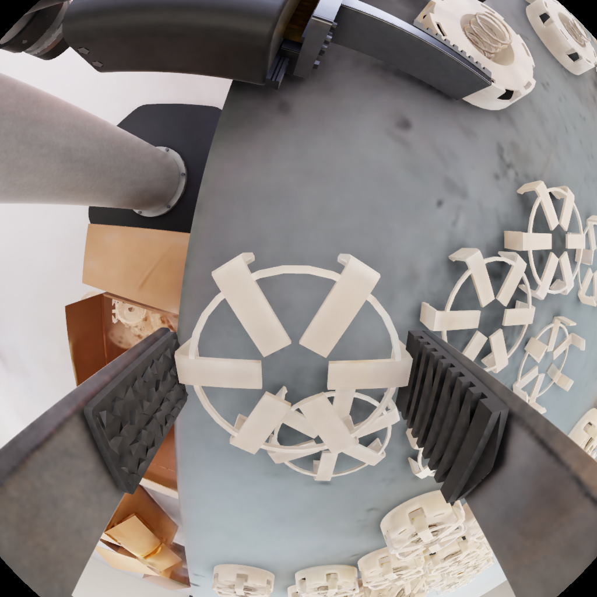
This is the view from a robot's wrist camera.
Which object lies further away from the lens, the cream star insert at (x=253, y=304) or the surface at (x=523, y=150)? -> The surface at (x=523, y=150)
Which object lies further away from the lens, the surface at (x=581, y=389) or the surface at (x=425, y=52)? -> The surface at (x=581, y=389)
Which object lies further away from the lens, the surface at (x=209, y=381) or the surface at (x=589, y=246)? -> The surface at (x=589, y=246)
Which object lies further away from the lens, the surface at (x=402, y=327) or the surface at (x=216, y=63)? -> The surface at (x=402, y=327)
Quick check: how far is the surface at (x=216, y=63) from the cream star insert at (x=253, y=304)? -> 3.2 inches
